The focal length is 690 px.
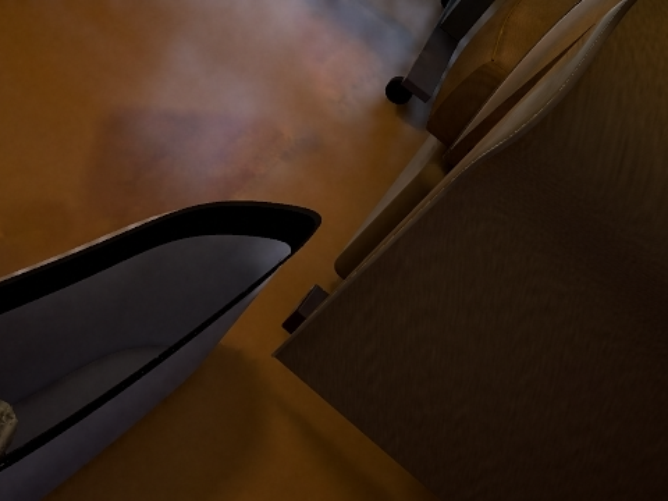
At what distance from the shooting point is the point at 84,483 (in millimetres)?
803

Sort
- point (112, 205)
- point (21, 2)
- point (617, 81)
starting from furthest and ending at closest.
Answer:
point (21, 2) > point (112, 205) > point (617, 81)

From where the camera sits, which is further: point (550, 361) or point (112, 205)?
point (112, 205)

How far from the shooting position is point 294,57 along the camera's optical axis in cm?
146.3

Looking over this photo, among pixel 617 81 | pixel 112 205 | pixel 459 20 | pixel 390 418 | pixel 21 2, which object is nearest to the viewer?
pixel 617 81

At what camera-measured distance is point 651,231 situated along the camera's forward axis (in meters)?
0.538

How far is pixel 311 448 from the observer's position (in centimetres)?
98.3

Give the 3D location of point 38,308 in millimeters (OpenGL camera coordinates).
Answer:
(-260, -51, -599)

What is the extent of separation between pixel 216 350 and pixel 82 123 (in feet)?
1.402

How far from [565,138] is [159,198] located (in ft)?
2.351

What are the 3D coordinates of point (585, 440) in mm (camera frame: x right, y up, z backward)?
(278, -211, -784)

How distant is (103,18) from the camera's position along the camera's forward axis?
1238mm

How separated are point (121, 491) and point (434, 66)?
1108 millimetres

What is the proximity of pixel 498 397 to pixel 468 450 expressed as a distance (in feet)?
0.381

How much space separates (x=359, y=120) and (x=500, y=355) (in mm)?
802

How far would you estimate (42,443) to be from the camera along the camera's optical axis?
1.667ft

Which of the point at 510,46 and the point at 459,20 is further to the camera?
the point at 459,20

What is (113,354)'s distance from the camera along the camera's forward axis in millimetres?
894

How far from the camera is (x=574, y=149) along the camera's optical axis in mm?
527

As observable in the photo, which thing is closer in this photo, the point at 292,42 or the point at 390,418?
the point at 390,418

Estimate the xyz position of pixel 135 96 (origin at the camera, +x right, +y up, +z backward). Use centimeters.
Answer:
(-34.1, 26.4, -117.5)

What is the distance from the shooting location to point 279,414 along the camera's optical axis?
98.6 cm

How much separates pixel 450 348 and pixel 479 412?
99mm
